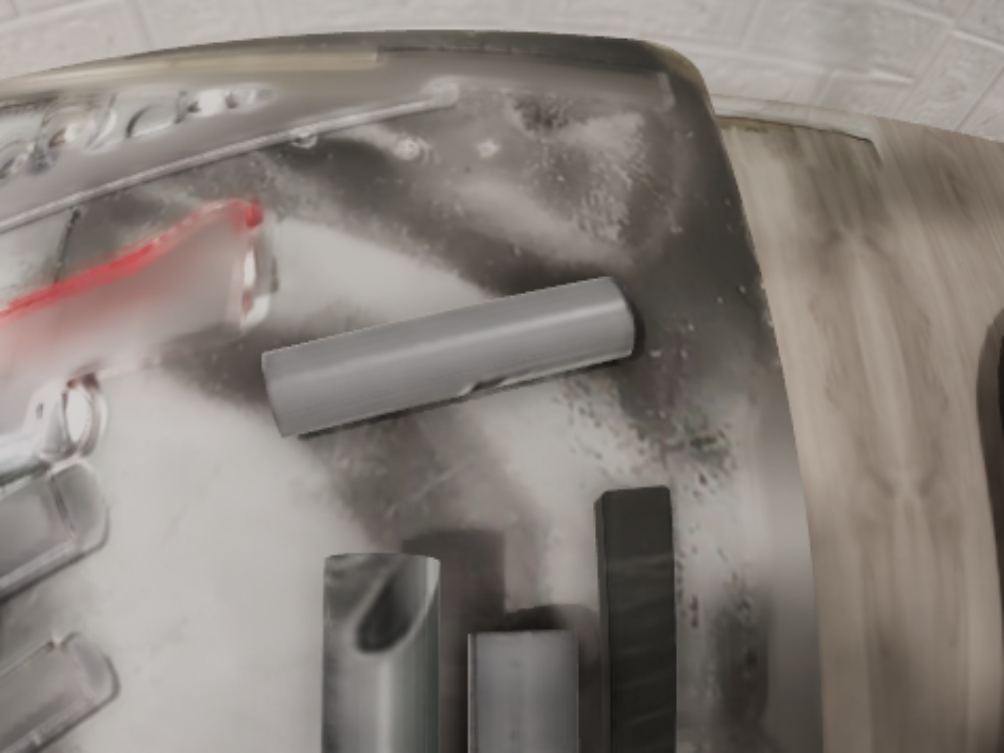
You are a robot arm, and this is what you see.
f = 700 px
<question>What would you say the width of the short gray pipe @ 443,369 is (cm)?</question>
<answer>2.1 centimetres or so.</answer>
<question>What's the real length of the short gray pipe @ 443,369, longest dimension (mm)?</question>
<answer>About 91 millimetres.</answer>
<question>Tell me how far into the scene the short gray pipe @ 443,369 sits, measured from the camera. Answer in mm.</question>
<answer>165 millimetres or so.</answer>
